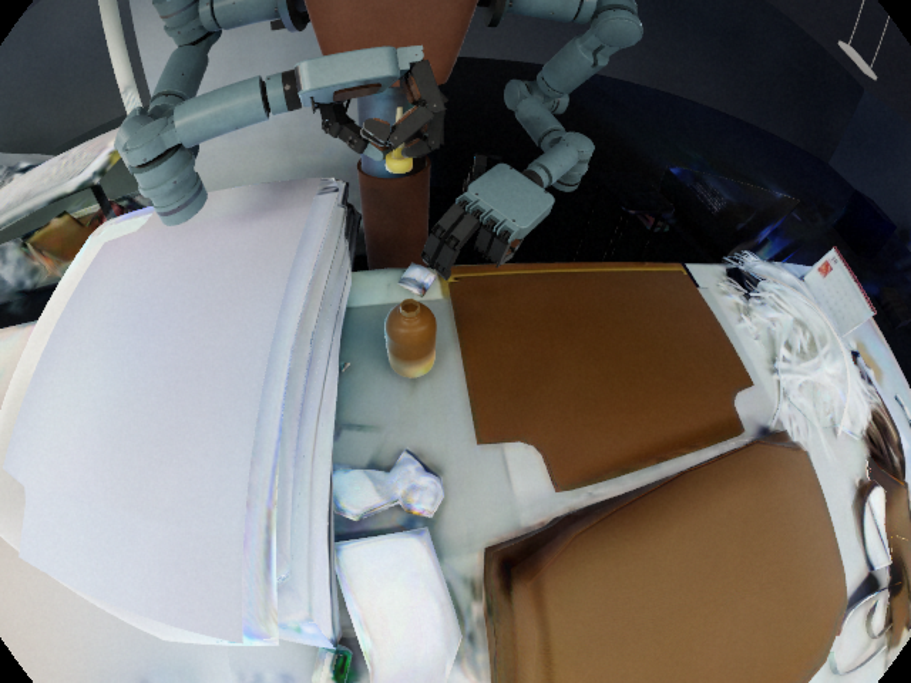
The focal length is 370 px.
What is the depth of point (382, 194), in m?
0.706
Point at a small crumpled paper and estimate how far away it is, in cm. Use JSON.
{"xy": [412, 279], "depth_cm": 63.2}
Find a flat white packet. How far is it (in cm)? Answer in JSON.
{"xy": [397, 646], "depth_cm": 30.1}
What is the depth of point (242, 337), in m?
0.323
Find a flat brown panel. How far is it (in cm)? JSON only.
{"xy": [592, 343], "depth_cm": 59.7}
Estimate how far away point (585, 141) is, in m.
0.573
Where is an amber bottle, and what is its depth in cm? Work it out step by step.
Location: (414, 320)
Edges: (386, 338), (435, 338)
Apparent size = 435 − 386 = 49 px
Physical size ≈ 6.3 cm
Distance from the camera = focal length × physical size ÷ apparent size = 370 × 6.3 ÷ 49 = 47.6 cm
